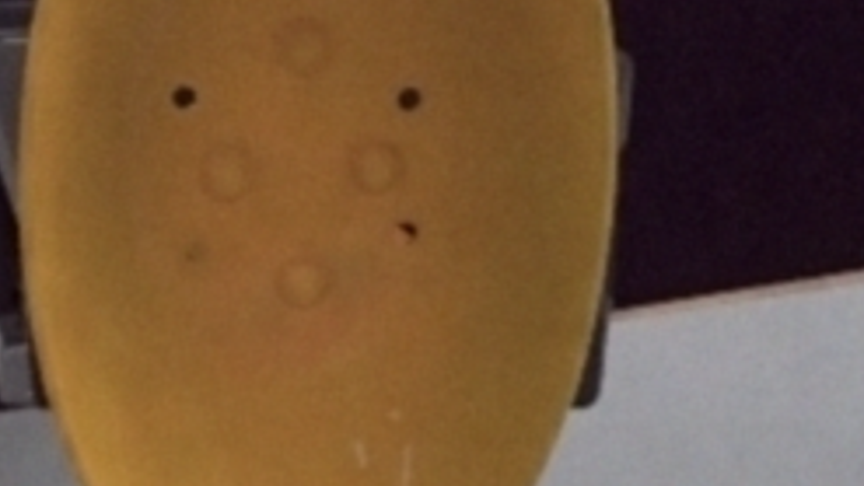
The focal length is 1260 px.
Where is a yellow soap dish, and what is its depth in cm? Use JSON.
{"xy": [295, 424], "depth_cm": 20.5}
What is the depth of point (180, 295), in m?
0.194
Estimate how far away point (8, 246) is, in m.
0.231
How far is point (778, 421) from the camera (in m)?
0.450
